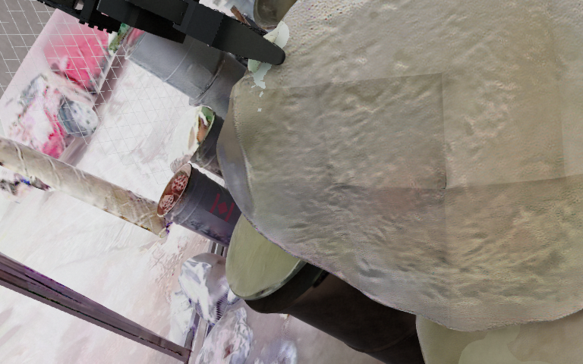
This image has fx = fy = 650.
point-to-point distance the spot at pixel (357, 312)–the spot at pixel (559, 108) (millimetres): 818
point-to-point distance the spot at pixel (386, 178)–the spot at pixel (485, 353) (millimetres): 262
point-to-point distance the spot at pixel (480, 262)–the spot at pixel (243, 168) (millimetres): 232
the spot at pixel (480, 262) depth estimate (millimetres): 590
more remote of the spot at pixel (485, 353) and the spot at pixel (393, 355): spot at pixel (393, 355)
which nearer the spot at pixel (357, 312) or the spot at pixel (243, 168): spot at pixel (243, 168)
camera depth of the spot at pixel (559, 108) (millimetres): 524
